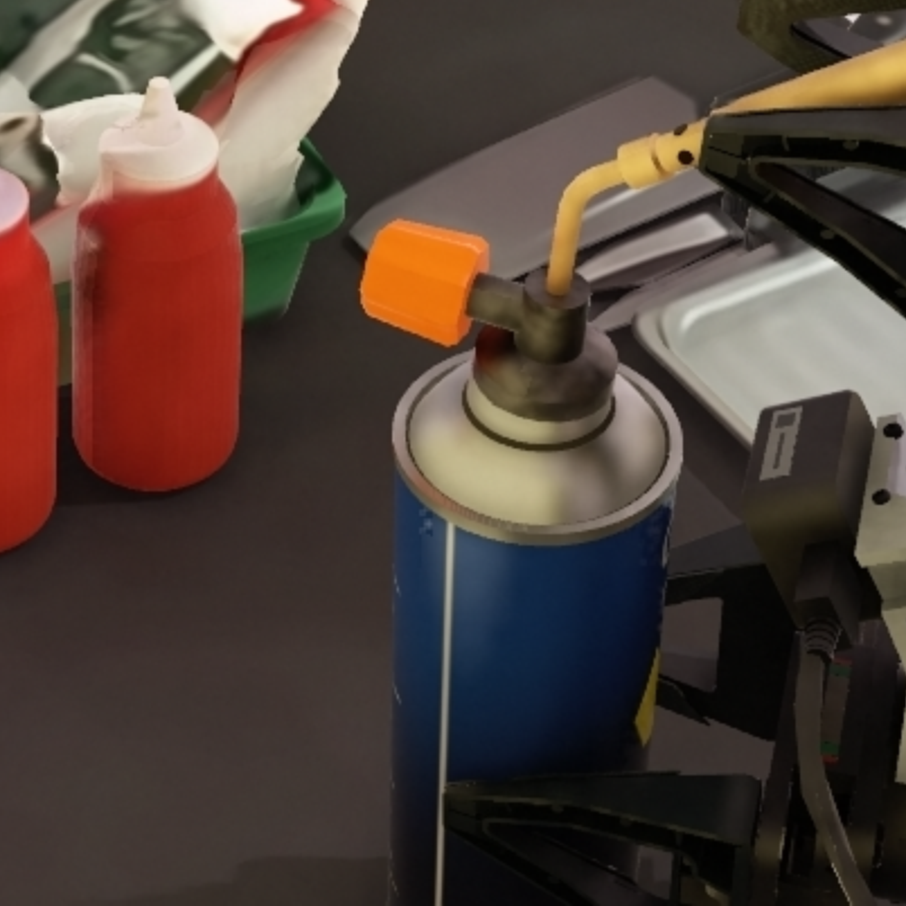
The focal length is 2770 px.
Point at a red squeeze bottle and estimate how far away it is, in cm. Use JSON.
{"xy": [190, 300], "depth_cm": 85.8}
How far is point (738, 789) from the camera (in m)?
0.638
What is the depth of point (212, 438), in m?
0.897
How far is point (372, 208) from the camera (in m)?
1.018
